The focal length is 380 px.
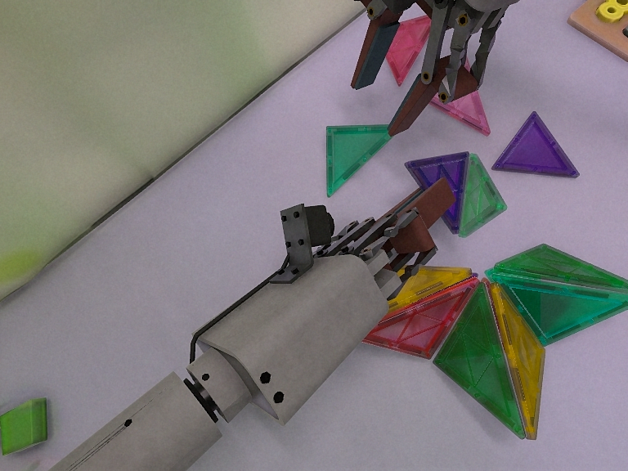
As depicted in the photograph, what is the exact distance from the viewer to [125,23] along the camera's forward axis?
252 mm

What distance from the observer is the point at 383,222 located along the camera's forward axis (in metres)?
0.244

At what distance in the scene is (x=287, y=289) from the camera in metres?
0.206

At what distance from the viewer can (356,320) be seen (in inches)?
7.61

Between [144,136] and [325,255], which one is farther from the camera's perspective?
[144,136]

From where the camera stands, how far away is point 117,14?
245 millimetres

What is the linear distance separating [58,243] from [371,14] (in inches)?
12.67

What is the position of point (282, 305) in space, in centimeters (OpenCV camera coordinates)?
(-1.5, 3.4, 18.7)

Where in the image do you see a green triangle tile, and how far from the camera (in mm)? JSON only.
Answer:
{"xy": [571, 305], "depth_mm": 268}

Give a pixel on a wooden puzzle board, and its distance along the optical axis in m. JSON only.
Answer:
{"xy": [620, 46], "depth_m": 0.368}

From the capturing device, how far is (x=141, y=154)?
339 mm

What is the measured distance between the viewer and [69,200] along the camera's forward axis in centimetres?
32.6

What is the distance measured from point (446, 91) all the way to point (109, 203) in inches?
12.03

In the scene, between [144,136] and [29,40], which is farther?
[144,136]

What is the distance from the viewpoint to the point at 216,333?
20.0cm

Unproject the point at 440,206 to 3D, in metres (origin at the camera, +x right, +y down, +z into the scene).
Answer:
(0.093, -0.021, 0.281)

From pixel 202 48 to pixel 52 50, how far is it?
10.8 cm

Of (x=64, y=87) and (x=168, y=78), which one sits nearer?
(x=64, y=87)

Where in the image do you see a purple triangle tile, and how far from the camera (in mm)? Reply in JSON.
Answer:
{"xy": [547, 159], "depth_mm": 336}

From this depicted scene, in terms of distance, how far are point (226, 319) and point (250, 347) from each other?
0.172 feet
